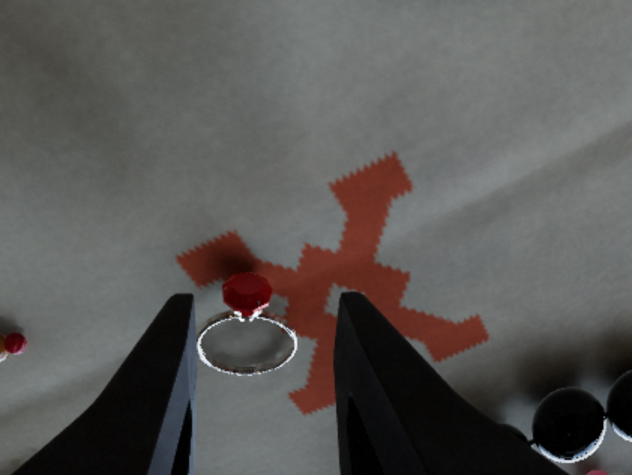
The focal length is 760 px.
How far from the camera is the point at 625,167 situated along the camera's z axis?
12.0 centimetres

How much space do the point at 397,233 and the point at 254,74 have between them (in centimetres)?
3.7

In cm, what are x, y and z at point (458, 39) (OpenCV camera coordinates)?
(2.1, -2.7, 10.3)

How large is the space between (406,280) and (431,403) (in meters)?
0.056

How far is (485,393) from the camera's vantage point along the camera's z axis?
0.497ft

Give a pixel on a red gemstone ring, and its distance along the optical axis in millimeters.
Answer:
(254, 287), 120 millimeters

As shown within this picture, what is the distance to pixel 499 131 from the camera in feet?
0.371

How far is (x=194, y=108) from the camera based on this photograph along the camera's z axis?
106mm

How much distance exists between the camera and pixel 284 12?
0.098 metres

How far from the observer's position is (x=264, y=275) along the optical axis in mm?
126

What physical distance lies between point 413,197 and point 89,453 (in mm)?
71

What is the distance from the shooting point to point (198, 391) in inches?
5.62

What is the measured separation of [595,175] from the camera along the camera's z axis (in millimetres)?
120

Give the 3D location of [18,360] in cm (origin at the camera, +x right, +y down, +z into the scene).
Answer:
(-5.6, 2.4, 13.5)
